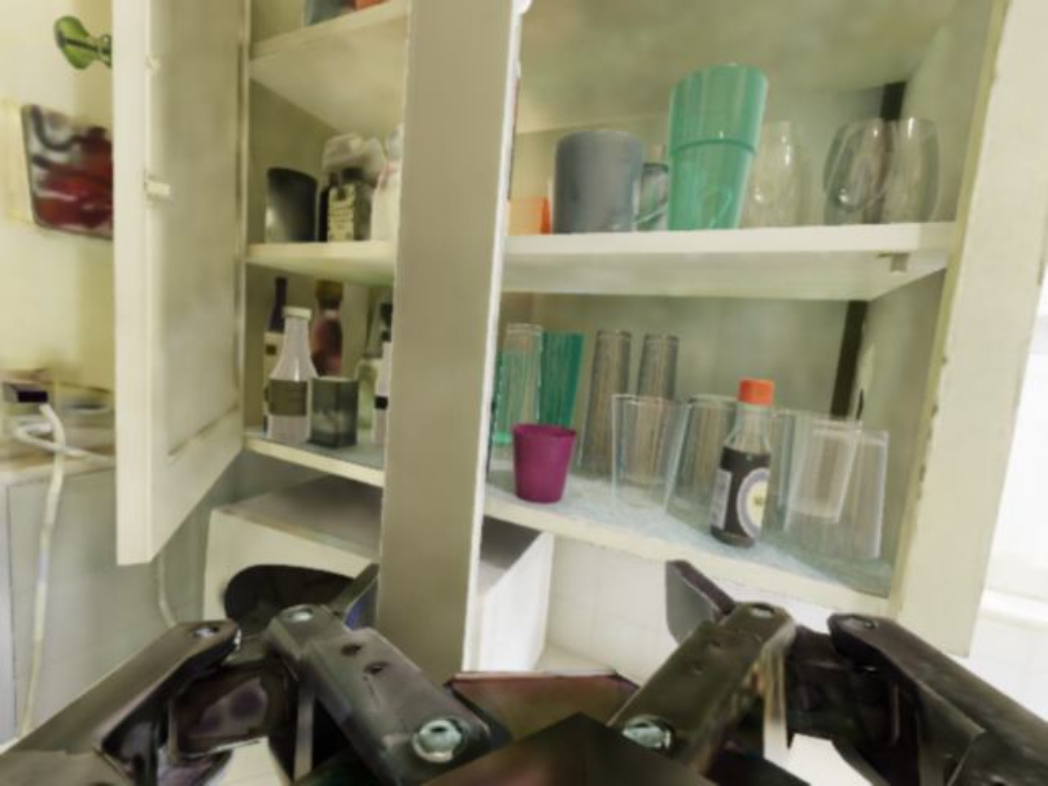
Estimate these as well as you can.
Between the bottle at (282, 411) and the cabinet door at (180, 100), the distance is 41cm.
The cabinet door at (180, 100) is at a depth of 40cm.
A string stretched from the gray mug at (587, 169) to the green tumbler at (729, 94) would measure 14cm.
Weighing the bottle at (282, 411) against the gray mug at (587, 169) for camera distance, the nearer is the gray mug.
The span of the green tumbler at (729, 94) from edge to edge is 8cm.
